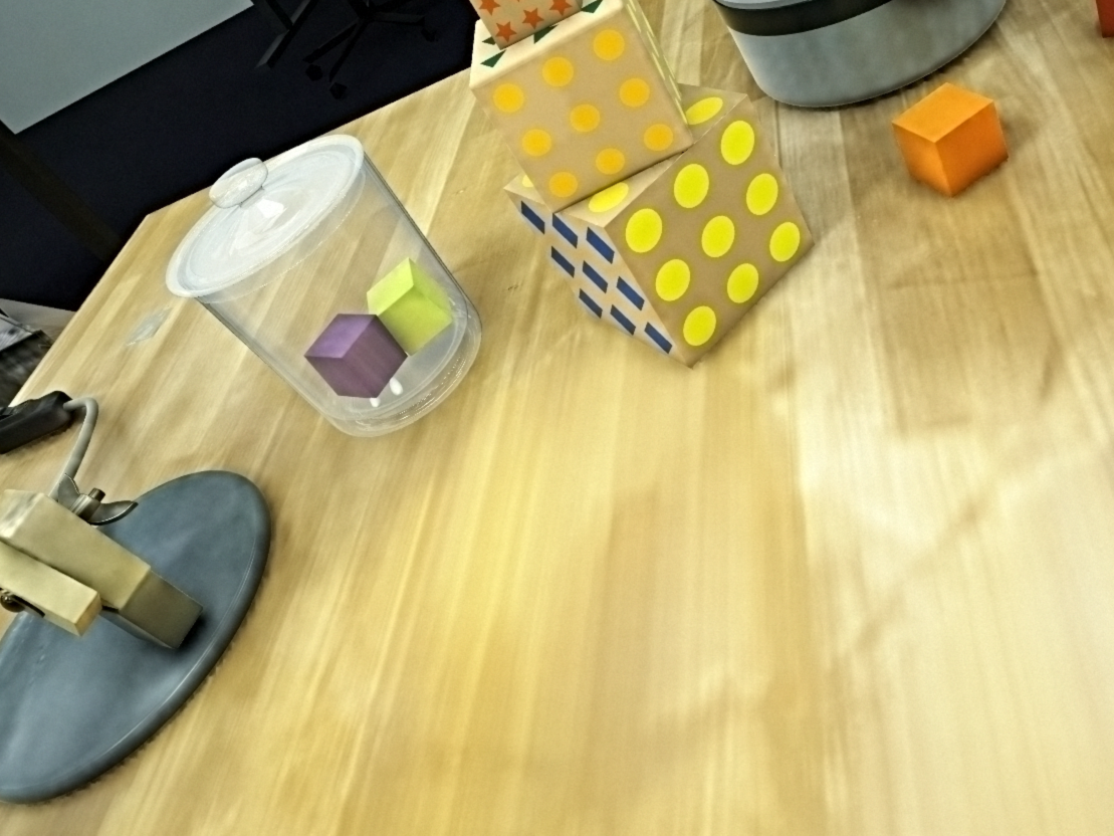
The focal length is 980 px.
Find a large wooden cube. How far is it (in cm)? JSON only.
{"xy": [687, 226], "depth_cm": 33.1}
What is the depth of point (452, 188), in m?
0.559
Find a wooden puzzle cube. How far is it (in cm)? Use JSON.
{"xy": [612, 106], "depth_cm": 30.8}
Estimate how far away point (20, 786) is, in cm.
35.9
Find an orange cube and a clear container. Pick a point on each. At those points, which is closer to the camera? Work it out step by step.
Orange cube: pixel (942, 128), depth ≈ 33.7 cm
Clear container: pixel (391, 314), depth ≈ 38.2 cm
Compare the depths: 33.7 < 38.2
Answer: orange cube
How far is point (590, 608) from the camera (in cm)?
30.0
